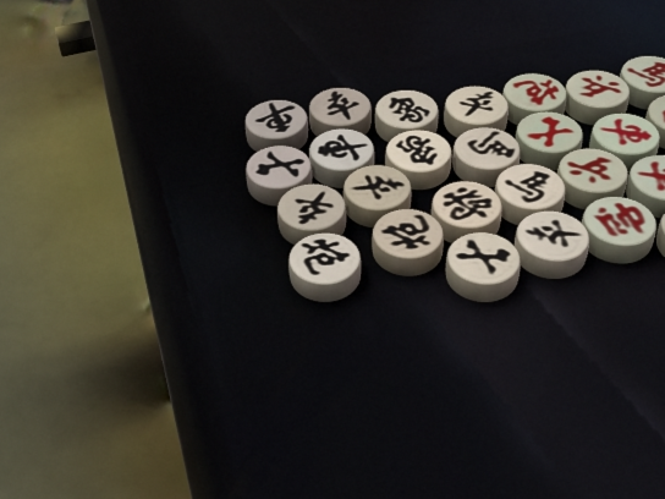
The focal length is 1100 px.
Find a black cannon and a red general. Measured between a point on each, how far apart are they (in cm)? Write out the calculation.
Black cannon: pixel (413, 240), depth: about 40.9 cm
Red general: pixel (625, 224), depth: about 40.9 cm
Difference across the image: about 7.9 cm
Depth difference = 40.9 - 40.9 = 0.0 cm
Total distance = sqrt(difference across the image^2 + depth difference^2) = sqrt(7.9^2 + 0.0^2) = 7.9 cm
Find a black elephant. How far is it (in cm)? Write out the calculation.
Position in the image: (411, 148)
Edge pixels: (385, 160), (451, 160)
Size in pixels = 451 - 385 = 66 px
Real size: about 2.6 cm
Depth = focal length * real size / size in pixels = 1100 * 2.6 / 66 = 43.3 cm
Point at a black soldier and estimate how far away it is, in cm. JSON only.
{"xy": [543, 236], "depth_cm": 40.6}
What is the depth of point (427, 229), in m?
0.413
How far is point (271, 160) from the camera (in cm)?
44.6
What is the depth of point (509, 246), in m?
0.404
